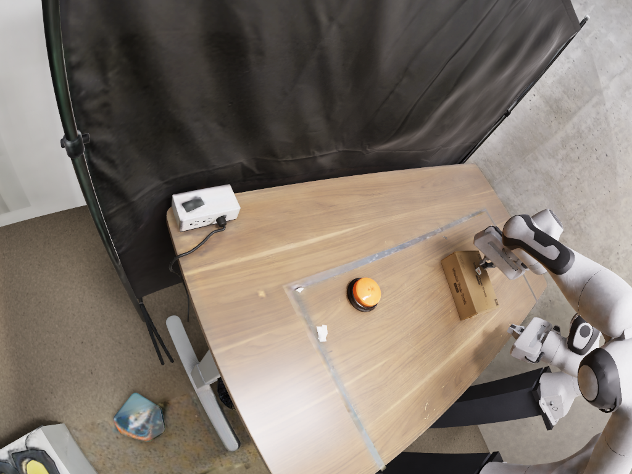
What depth does the camera see the white power box at pixel <199, 208> at? Round it. Say it as you would aloud.
=> sixty-four centimetres
What's the range from the camera to the cardboard packing box at pixel <458, 270>? Round it. Say it as you would aloud.
=> ninety centimetres
Work out how far pixel <415, 50> is from the camera's viewpoint. Round it. Say it as you would aloud.
=> sixty centimetres
What's the depth of the orange button at pixel <369, 293> in this frame? Round it. Say it as you would aloud.
=> seventy-three centimetres
